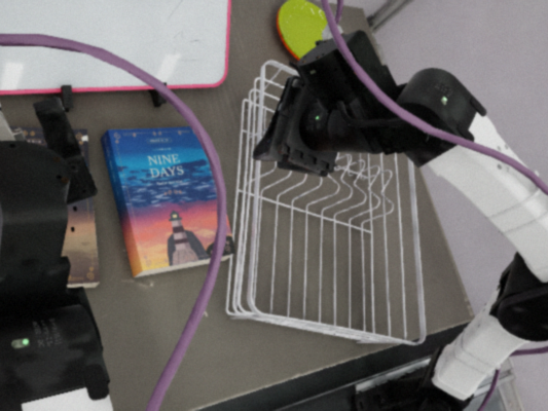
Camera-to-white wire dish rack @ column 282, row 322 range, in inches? 31.6
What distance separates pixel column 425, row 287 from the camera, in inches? 42.0
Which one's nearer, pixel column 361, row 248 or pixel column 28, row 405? pixel column 28, row 405
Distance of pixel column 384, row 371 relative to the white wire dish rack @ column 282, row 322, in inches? 10.8
